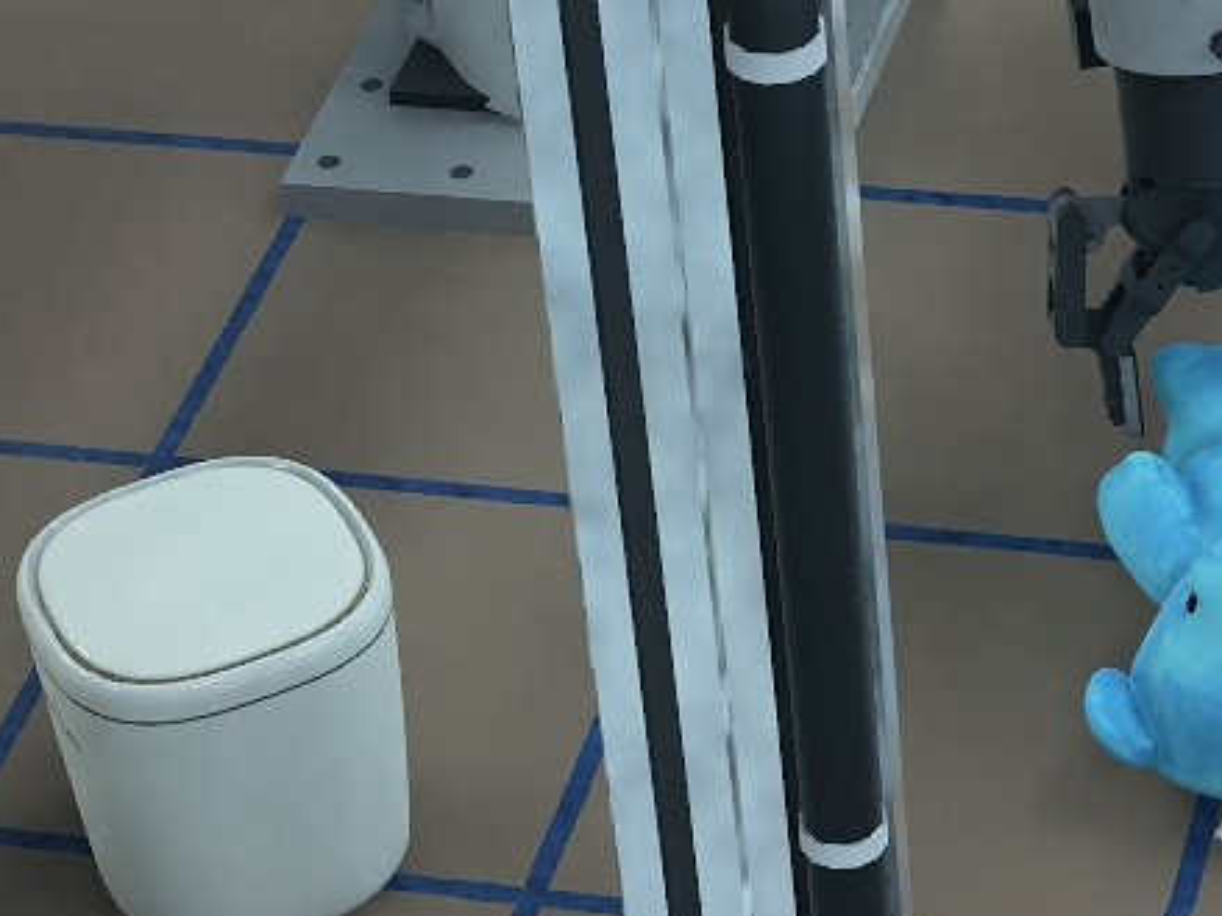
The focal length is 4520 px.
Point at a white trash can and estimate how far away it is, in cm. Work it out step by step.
Location: (268, 716)
Endpoints: (61, 754), (397, 653)
Size in the image = √((397 - 61)² + (754 - 653)²) = 351 px
Physical size ≈ 13.2 cm
Distance = focal length × physical size / size in the image = 4520 × 13.2 / 351 = 170.0 cm
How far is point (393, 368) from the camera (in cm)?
201.3
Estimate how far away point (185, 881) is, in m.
1.692
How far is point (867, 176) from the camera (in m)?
2.108
